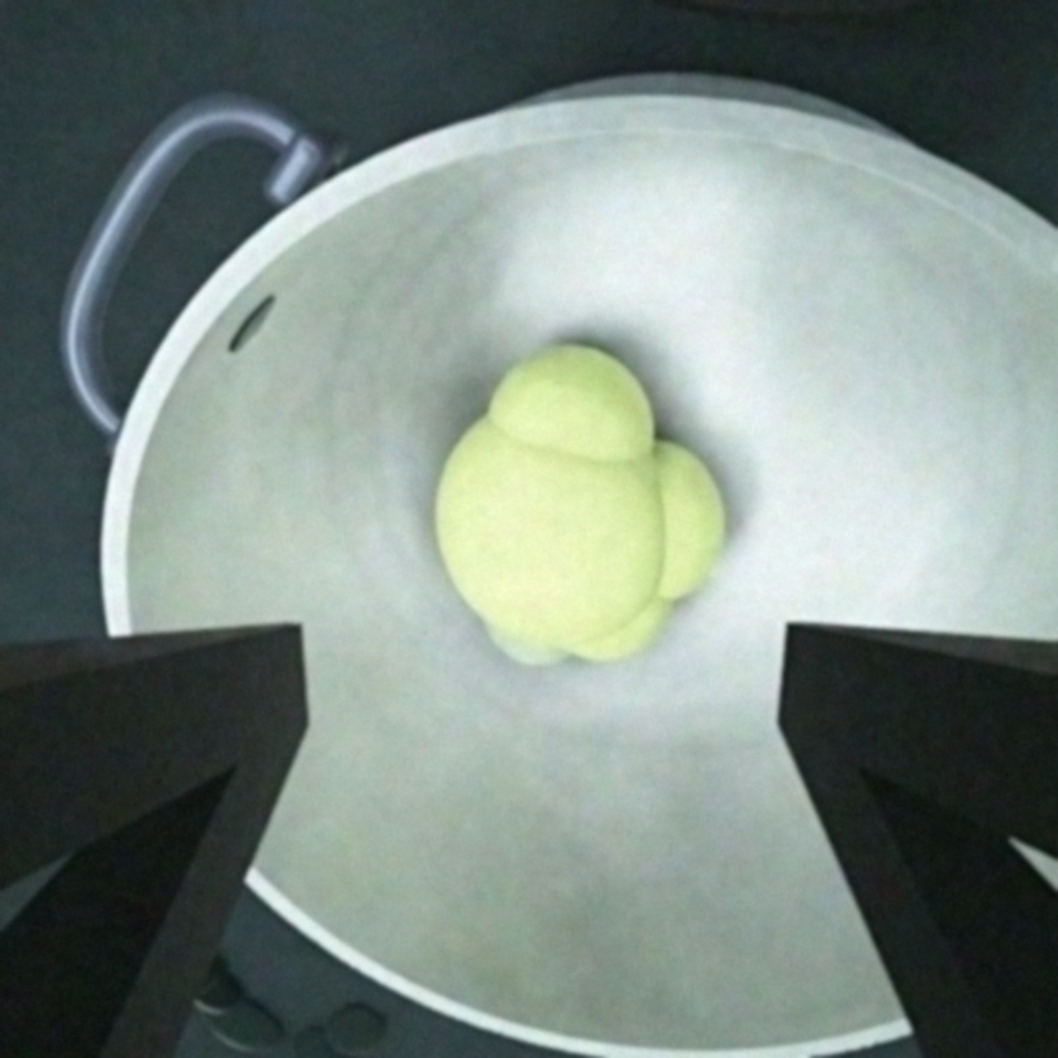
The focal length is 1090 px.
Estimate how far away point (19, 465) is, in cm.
18.5
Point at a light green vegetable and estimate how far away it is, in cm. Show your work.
Position in the image: (615, 541)
Endpoints: (489, 413), (659, 631)
Apparent size = √((659 − 489)² + (631 − 413)²) = 276 px
Physical size ≈ 4.0 cm
Depth = focal length × physical size ÷ apparent size = 1090 × 4.0 ÷ 276 = 15.8 cm
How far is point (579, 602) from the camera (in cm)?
14.8
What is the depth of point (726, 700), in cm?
17.6
